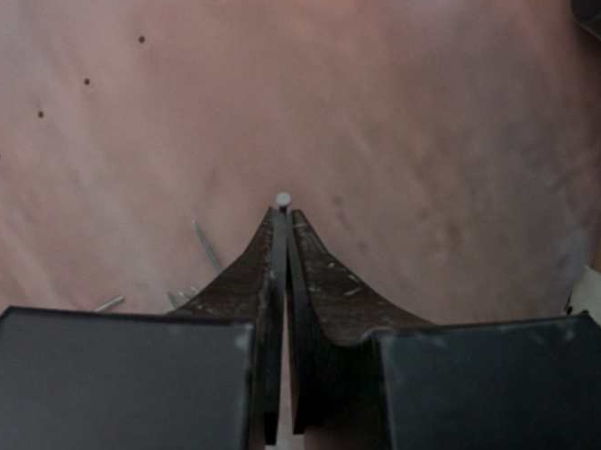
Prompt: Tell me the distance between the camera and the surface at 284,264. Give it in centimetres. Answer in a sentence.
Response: Its depth is about 9.7 centimeters.

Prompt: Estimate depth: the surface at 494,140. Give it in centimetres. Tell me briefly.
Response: About 17.0 centimeters from the camera.

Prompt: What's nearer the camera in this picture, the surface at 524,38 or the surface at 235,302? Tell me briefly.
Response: Should be the surface at 235,302.

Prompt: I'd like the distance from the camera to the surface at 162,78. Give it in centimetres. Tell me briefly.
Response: 17.0 centimeters from the camera.

